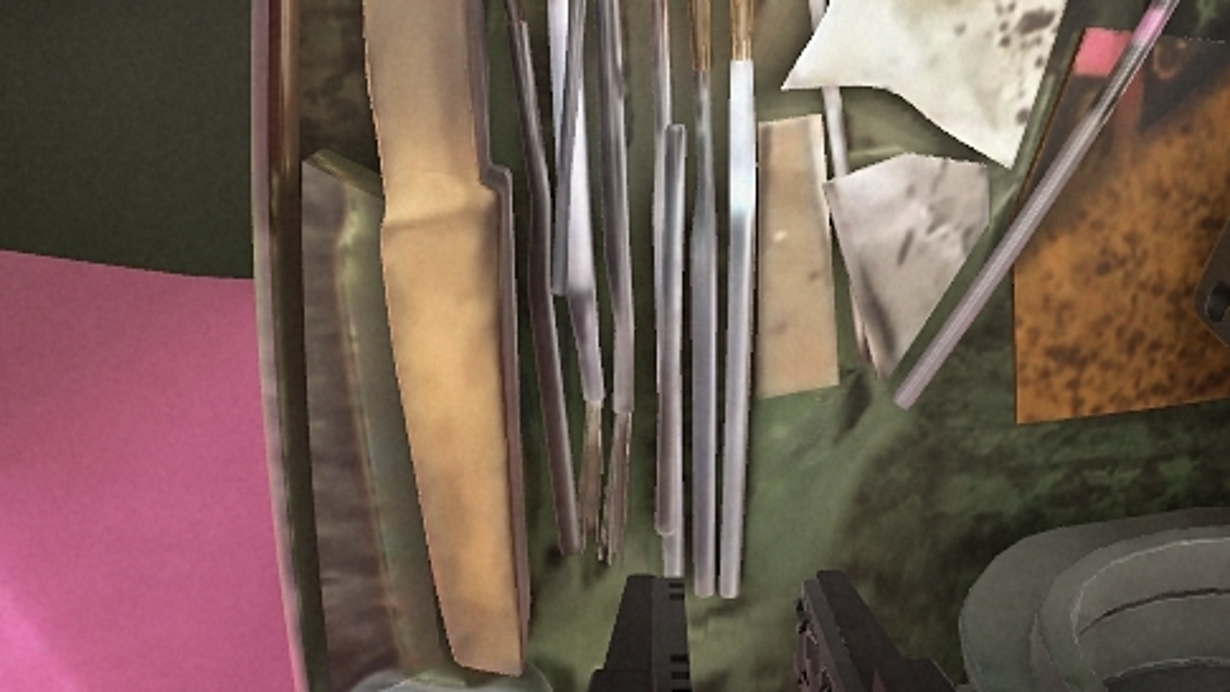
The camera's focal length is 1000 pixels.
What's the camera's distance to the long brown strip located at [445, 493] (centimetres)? 19.0
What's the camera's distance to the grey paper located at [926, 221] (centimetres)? 20.9
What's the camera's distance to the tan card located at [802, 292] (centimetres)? 21.2
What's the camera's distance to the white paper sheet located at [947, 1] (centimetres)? 19.6
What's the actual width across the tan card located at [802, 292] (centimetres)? 1.6
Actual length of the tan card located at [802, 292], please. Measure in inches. 2.4
